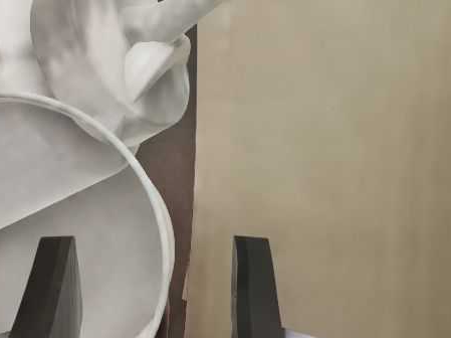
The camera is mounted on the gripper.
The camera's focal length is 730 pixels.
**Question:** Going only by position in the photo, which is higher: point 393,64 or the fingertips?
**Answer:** point 393,64

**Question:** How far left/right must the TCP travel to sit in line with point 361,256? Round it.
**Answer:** 8cm to the right

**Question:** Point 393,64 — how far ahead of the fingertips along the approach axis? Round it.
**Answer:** 21cm

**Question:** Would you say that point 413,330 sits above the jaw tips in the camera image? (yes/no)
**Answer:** no

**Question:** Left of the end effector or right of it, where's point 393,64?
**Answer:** right

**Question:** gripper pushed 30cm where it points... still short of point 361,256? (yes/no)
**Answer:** no

